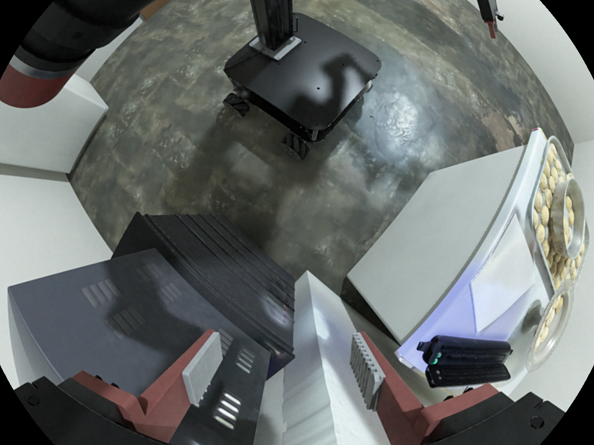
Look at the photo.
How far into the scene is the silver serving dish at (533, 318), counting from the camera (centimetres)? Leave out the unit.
36.7

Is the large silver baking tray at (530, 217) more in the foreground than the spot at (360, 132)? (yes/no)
Yes.

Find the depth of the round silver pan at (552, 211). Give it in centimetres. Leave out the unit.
35.1

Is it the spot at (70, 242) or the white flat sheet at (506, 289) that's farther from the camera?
spot at (70, 242)

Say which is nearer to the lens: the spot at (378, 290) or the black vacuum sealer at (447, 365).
black vacuum sealer at (447, 365)

